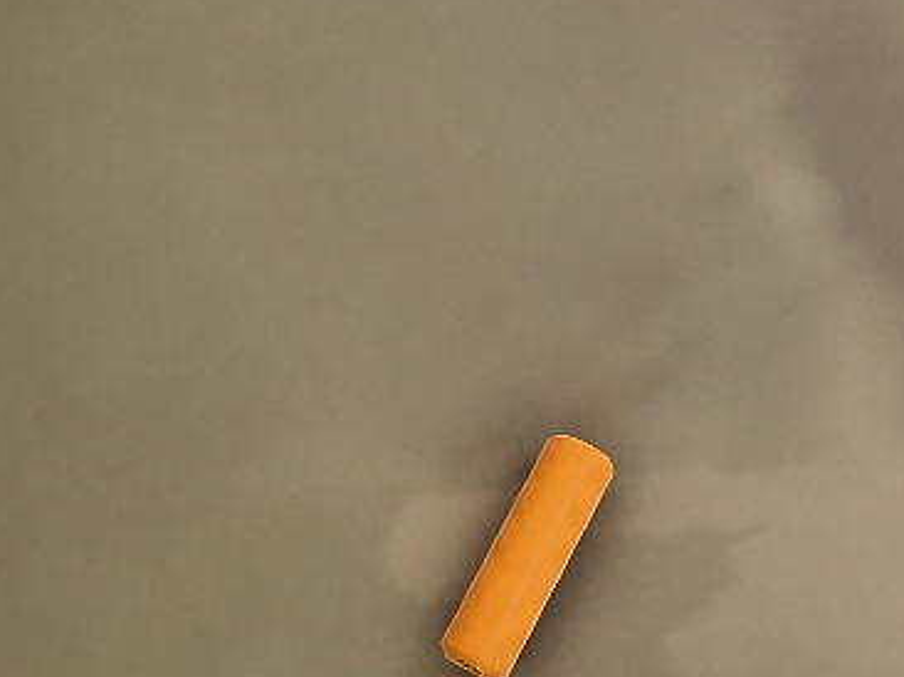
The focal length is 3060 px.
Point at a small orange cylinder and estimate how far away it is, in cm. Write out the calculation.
Pixel: (514, 604)
Edges: (468, 669), (587, 444)
Size in the image = √((587 - 468)² + (669 - 444)²) = 255 px
Real size ≈ 4.4 cm
Depth = focal length × real size / size in the image = 3060 × 4.4 / 255 = 52.8 cm
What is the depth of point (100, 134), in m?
0.565
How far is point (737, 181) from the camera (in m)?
0.551
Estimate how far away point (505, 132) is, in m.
0.558
